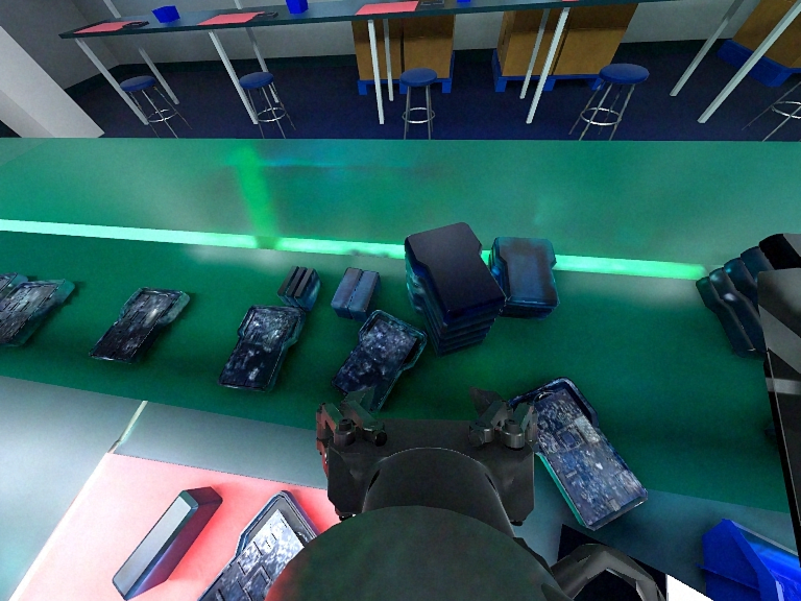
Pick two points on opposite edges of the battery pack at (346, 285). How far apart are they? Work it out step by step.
Physical size ~ 9.3 cm
Edges: (340, 317), (350, 267)
Size in the image = sqrt((350 - 340)**2 + (317 - 267)**2) = 51 px
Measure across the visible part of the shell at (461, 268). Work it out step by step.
Physical size ~ 8.0 cm
Edges: (427, 284), (482, 259)
Size in the image = sqrt((482 - 427)**2 + (284 - 259)**2) = 60 px
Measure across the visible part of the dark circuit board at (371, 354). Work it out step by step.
Physical size ~ 8.6 cm
Edges: (356, 344), (400, 374)
Size in the image = sqrt((400 - 356)**2 + (374 - 344)**2) = 53 px
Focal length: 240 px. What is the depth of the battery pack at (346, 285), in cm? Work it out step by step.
Distance = focal length * physical size / size in the image = 240 * 9.3 / 51 = 43.8 cm
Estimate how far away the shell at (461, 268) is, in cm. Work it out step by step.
Distance = focal length * physical size / size in the image = 240 * 8.0 / 60 = 32.0 cm
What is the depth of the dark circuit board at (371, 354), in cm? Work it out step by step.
Distance = focal length * physical size / size in the image = 240 * 8.6 / 53 = 38.9 cm
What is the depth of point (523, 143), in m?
0.73
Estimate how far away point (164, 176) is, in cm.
76.0
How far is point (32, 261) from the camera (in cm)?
58.8
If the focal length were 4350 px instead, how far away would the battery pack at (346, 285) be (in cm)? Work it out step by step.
Distance = focal length * physical size / size in the image = 4350 * 9.3 / 51 = 793.2 cm
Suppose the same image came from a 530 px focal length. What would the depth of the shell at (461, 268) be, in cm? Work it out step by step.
Distance = focal length * physical size / size in the image = 530 * 8.0 / 60 = 70.7 cm
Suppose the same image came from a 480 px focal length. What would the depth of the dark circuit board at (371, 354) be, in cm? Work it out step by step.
Distance = focal length * physical size / size in the image = 480 * 8.6 / 53 = 77.9 cm
